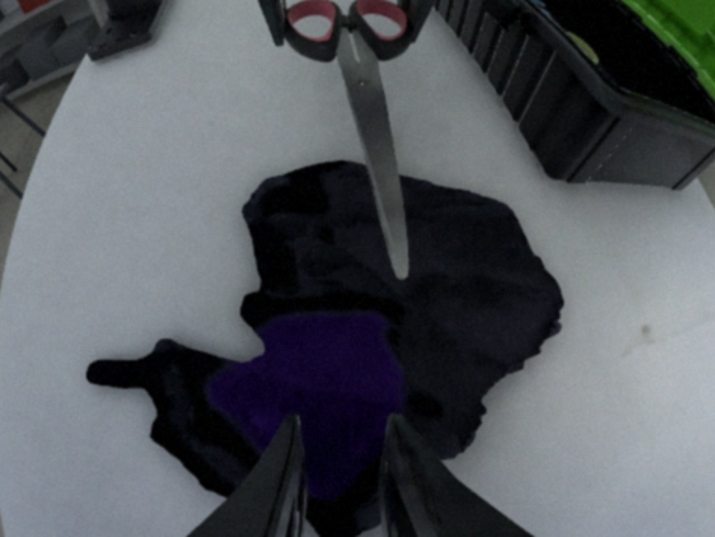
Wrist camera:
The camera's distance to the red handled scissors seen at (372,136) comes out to 4.5 inches.
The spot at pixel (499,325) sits 5.6 inches from the camera.
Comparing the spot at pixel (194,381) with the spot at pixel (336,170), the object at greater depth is the spot at pixel (336,170).
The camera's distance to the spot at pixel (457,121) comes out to 8.4 inches.
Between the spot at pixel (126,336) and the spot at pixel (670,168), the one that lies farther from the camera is the spot at pixel (670,168).
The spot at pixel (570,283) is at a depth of 6.8 inches.
